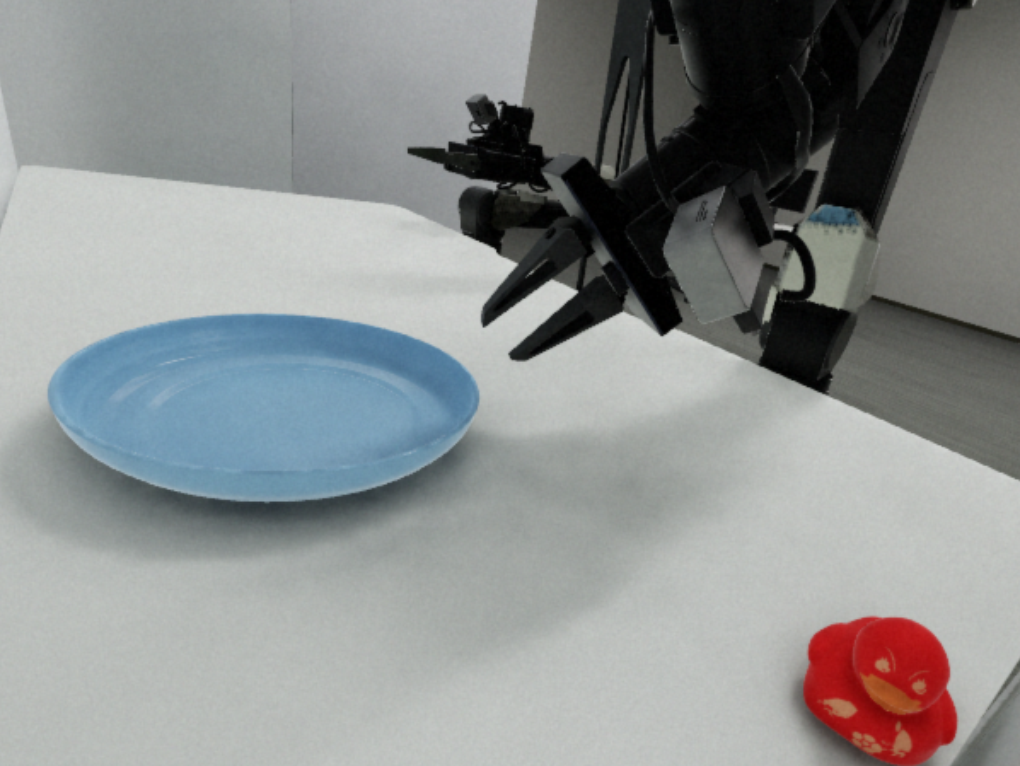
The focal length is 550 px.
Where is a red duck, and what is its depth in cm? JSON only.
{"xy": [879, 673], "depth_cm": 16.9}
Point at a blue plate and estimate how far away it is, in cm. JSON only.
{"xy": [360, 379], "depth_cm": 35.5}
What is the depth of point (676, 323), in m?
0.316
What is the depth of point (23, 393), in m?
0.278
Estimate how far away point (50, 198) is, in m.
0.660
